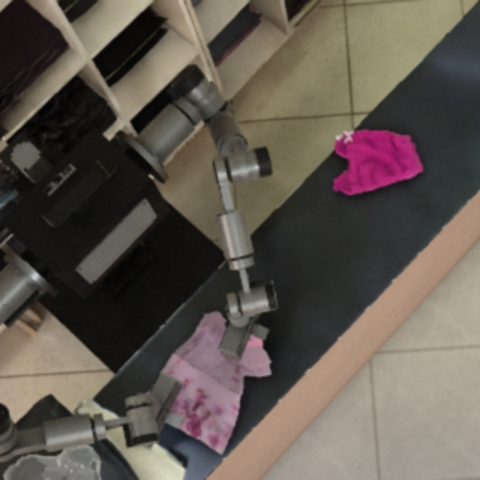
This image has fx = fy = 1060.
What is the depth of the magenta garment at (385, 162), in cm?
257.6
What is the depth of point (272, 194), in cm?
370.9
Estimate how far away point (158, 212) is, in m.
2.44
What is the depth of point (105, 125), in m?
3.06
